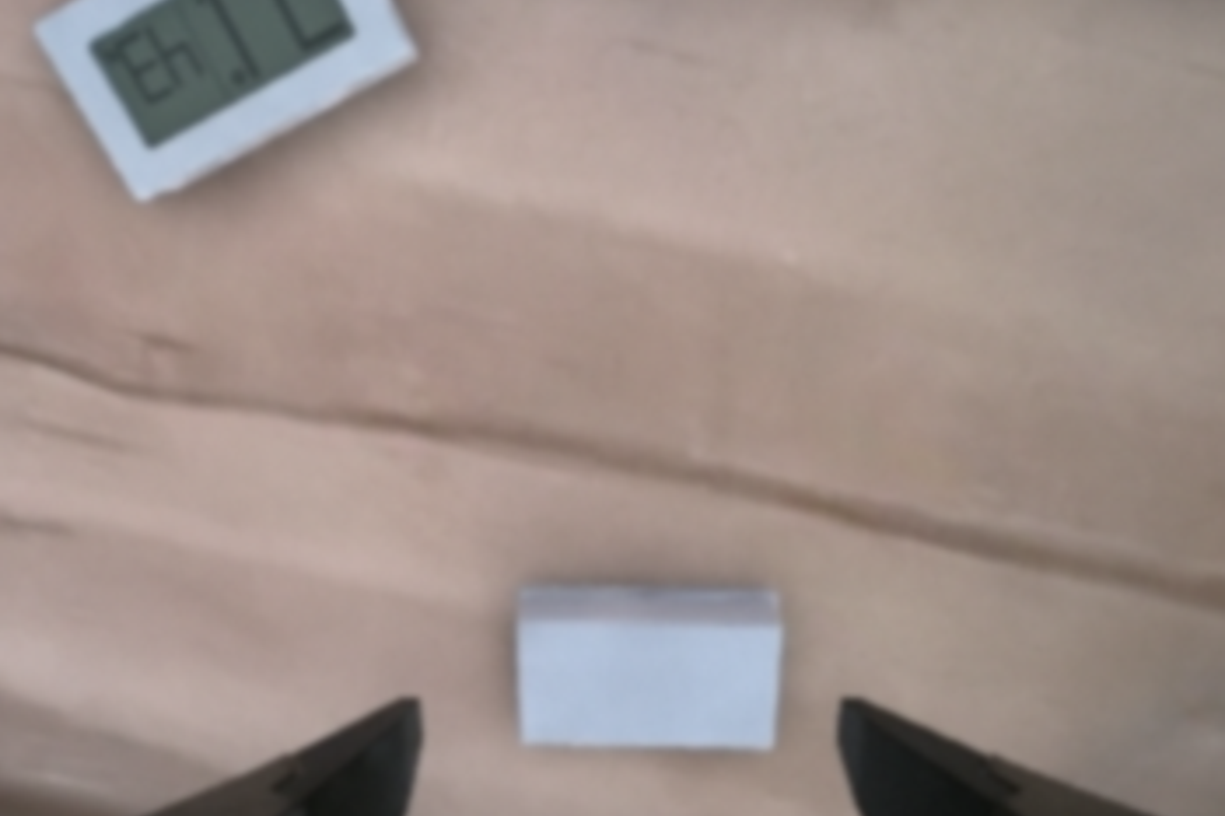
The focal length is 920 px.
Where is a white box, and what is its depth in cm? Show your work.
Location: (586, 656)
Edges: (518, 664), (779, 669)
Size in the image = sqrt((779 - 518)^2 + (669 - 664)^2) = 261 px
Real size ≈ 5.5 cm
Distance from the camera = focal length * real size / size in the image = 920 * 5.5 / 261 = 19.4 cm
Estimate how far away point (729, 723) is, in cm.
19.7
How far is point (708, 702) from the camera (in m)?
0.196
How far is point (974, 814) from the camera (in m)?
0.118
